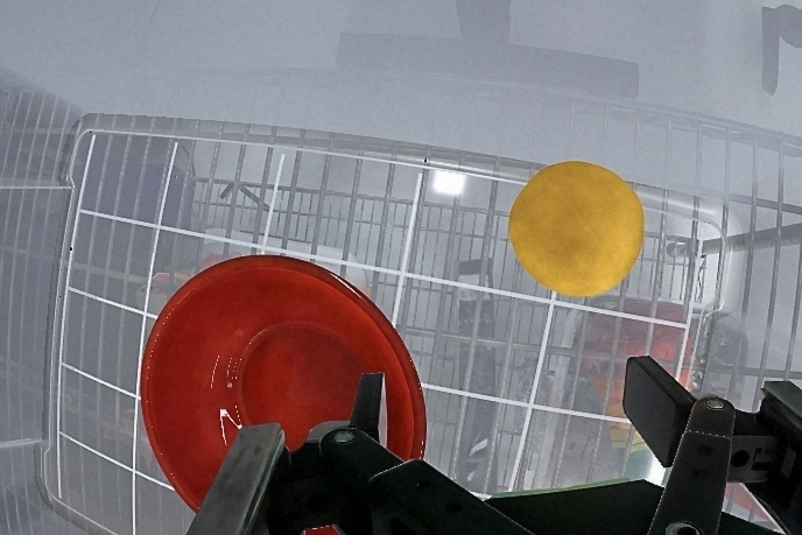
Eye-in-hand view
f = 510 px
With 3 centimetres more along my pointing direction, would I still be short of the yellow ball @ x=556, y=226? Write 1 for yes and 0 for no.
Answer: 1
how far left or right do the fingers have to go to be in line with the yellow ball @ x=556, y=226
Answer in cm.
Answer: For the yellow ball @ x=556, y=226: 3.1 centimetres to the right.
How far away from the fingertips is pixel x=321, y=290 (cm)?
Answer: Approximately 12.1 centimetres.
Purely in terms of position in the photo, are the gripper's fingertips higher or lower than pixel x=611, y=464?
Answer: The gripper's fingertips are higher in the photo.
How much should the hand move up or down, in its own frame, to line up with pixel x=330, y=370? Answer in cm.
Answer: The TCP, moving up or down in the gripper's own frame to center on pixel x=330, y=370, needs to go 4.6 centimetres down.
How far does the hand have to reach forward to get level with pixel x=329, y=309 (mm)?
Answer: Estimated 104 millimetres.
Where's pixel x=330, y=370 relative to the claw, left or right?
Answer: I'm going with left.
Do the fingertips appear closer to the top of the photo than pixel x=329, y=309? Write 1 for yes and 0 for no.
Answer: 0.
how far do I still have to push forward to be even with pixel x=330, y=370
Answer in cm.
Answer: 10.9 centimetres ahead.
